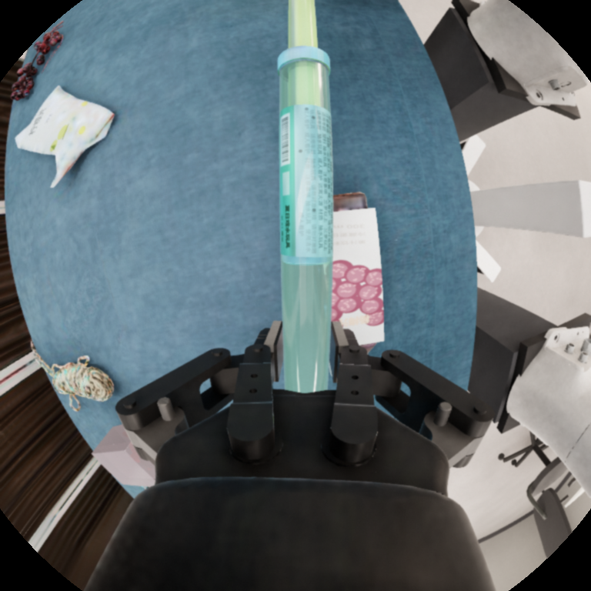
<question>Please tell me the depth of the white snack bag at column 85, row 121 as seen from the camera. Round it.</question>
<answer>approx. 17 cm</answer>
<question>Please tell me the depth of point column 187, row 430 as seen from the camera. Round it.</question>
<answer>approx. 6 cm</answer>
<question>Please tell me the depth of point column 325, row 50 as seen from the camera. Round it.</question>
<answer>approx. 17 cm</answer>
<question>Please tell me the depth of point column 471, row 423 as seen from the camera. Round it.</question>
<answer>approx. 6 cm</answer>
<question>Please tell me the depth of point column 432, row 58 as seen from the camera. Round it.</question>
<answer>approx. 23 cm</answer>
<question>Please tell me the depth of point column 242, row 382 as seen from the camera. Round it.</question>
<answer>approx. 8 cm</answer>
